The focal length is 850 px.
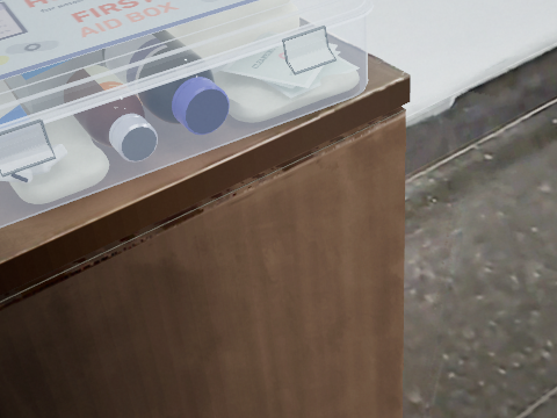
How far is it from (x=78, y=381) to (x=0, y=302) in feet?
0.226

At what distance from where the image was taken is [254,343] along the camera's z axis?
480 mm

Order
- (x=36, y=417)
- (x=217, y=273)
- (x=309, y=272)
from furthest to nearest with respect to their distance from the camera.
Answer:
(x=309, y=272)
(x=217, y=273)
(x=36, y=417)

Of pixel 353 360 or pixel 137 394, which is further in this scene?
pixel 353 360

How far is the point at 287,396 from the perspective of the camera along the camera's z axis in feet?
1.714

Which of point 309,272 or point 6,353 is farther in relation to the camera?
point 309,272

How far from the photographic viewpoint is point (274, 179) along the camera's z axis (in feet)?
1.404

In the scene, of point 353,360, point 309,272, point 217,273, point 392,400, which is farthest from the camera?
point 392,400

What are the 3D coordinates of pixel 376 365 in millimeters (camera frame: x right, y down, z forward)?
(65, 104, 566)

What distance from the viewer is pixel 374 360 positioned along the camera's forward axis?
56.1cm

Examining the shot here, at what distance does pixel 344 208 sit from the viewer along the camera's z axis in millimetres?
471

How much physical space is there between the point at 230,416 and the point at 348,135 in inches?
7.09

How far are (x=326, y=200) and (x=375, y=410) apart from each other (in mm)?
201

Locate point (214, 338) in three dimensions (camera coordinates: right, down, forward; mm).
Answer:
(-35, 70, 457)

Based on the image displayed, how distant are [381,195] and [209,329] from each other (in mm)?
123

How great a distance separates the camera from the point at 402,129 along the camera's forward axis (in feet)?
1.537

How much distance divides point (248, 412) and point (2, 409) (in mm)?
160

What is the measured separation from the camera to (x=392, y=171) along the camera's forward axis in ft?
1.577

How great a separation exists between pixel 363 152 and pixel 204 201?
9.8 cm

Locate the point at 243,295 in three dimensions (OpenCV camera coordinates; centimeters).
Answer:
(-1.9, 4.6, 45.5)

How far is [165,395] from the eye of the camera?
1.495ft

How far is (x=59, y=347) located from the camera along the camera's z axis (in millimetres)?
397

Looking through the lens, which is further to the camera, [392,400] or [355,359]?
[392,400]
